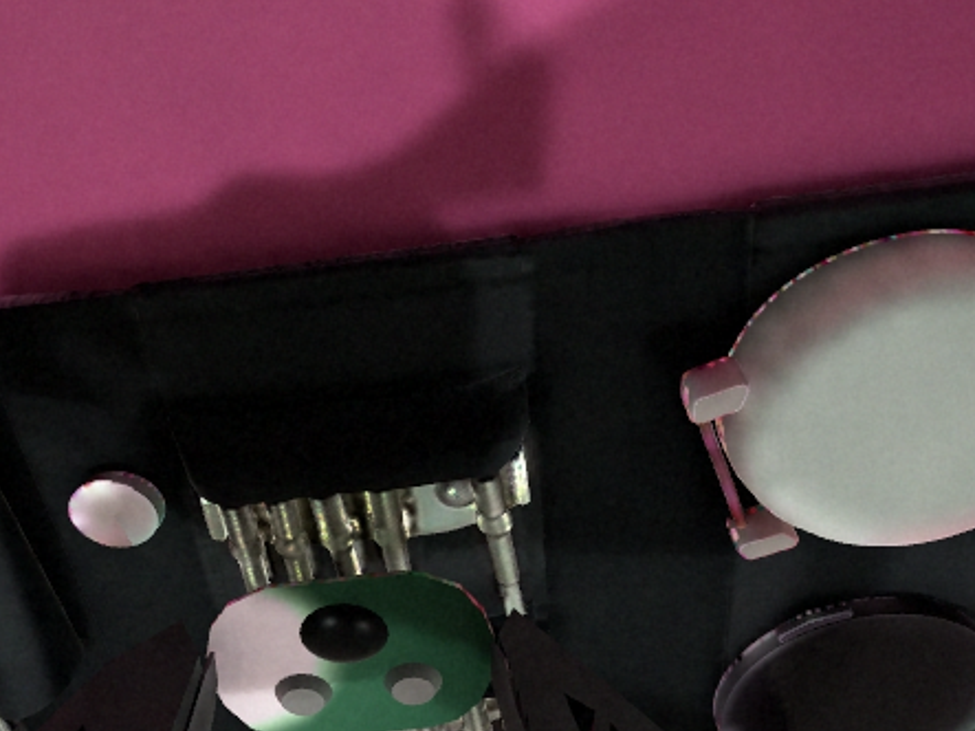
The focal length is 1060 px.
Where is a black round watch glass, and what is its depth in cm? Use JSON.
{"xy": [795, 681], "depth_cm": 15.1}
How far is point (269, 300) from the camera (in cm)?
12.1
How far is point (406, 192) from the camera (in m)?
0.117
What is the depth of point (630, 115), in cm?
11.2
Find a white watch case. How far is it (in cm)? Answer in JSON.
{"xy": [949, 428], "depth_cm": 11.9}
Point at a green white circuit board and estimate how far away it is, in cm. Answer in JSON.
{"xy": [390, 652], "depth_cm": 11.6}
